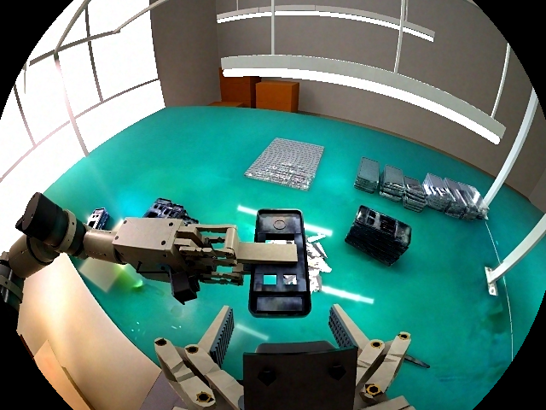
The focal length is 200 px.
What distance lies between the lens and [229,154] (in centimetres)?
72.3

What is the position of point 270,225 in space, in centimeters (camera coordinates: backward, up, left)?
(-23.2, -2.5, 0.3)

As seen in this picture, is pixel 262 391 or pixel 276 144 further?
pixel 276 144

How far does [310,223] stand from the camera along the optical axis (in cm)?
47.8

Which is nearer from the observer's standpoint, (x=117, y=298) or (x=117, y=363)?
(x=117, y=298)

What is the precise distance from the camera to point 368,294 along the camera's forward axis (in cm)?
33.9

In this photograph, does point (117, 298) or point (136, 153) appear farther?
point (136, 153)

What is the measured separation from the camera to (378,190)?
0.572 meters

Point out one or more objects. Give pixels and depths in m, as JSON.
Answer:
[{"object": "stack housing", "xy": [362, 217], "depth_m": 0.375}, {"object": "dark rectangular housing", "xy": [285, 306], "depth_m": 0.159}]

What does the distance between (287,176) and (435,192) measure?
491 millimetres

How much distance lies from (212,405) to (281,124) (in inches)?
40.33

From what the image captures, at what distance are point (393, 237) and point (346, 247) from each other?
11.8 cm

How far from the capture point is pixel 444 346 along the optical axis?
0.221 m

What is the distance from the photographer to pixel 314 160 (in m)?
0.679

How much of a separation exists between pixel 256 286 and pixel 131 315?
0.340 meters

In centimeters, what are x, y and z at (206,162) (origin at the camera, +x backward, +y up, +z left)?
(-68.4, 15.5, 24.6)

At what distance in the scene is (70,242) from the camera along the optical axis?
0.161 m

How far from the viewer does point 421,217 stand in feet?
1.587
